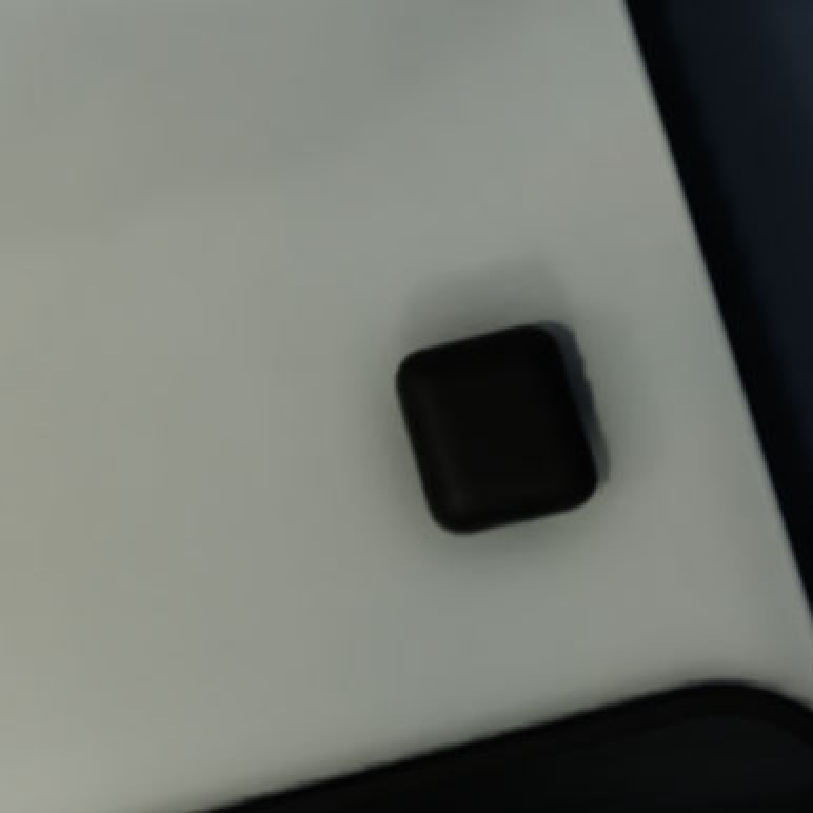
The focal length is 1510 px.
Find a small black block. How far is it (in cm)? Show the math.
Position in the image: (536, 455)
Endpoints: (470, 337), (521, 523)
Size in pixels = √((521 - 470)² + (523 - 337)²) = 193 px
Real size ≈ 2.2 cm
Depth = focal length × real size / size in pixels = 1510 × 2.2 / 193 = 17.2 cm
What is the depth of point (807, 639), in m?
0.179
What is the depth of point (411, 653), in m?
0.183
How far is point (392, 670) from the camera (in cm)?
18.3
